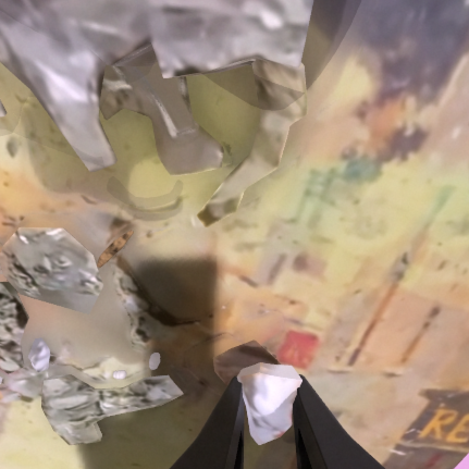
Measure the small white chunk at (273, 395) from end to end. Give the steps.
Real size ≈ 2.3 cm
Edges: (266, 363), (282, 435)
Size in the image = √((282 − 266)² + (435 − 363)²) = 74 px
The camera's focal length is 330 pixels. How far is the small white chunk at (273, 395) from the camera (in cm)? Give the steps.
Depth = focal length × real size ÷ size in the image = 330 × 2.3 ÷ 74 = 10.3 cm
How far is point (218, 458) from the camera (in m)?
0.062
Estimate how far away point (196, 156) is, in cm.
10.1
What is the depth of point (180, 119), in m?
0.094
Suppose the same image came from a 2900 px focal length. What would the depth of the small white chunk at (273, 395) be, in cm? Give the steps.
Depth = focal length × real size ÷ size in the image = 2900 × 2.3 ÷ 74 = 90.1 cm
